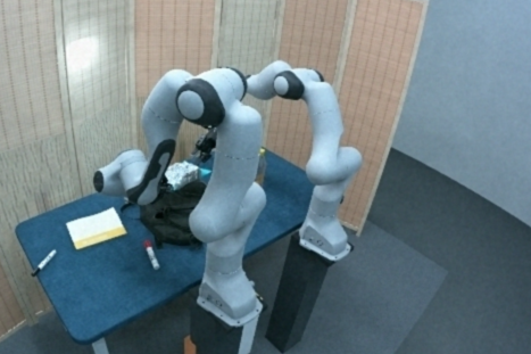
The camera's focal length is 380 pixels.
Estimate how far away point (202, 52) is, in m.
1.745
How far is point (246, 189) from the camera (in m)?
0.927
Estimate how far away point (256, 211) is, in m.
1.032
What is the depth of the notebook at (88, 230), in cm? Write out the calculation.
Real span ≈ 20.8 cm
Endpoints: (71, 236), (120, 220)
Apparent span = √((120 - 71)² + (236 - 220)²) = 52 px
Distance from the camera = focal length × real span / apparent span = 380 × 20.8 / 52 = 152.0 cm
